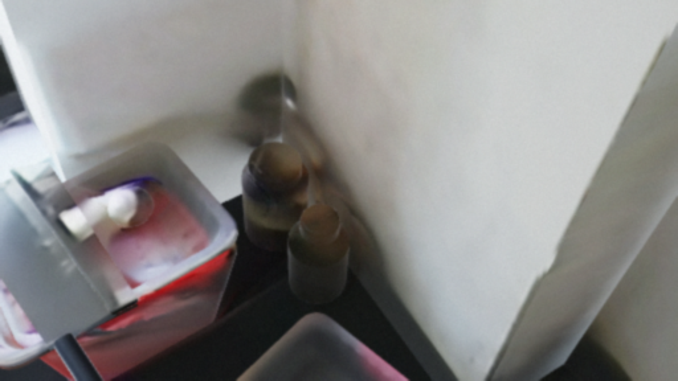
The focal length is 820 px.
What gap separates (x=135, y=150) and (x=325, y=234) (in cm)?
19.8

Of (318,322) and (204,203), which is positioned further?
(318,322)

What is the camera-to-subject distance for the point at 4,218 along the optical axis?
707 mm

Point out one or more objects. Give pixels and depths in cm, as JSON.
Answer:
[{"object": "white garlic bulb", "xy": [133, 204], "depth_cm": 73.7}, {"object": "cleaver knife", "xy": [62, 291], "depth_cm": 66.9}, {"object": "small brown jar", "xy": [315, 237], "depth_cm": 80.2}]

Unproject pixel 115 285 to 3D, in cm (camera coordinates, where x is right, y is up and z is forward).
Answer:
(-18.3, -7.8, 66.8)

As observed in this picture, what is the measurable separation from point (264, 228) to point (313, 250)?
0.296ft

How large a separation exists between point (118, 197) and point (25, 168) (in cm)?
8.5

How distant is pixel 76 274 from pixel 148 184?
12.8 centimetres

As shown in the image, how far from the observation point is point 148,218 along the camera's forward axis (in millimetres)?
761

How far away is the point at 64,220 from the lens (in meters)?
0.702

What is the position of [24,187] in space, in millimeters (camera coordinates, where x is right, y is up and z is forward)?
(-277, 3, 719)

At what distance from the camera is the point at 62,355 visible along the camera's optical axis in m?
0.627

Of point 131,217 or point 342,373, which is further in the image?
point 342,373

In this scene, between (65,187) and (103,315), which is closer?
(103,315)

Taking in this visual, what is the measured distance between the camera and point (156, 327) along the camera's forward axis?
30.59 inches

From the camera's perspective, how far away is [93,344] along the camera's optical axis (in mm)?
719

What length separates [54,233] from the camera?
0.694 m

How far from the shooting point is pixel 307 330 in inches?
32.13
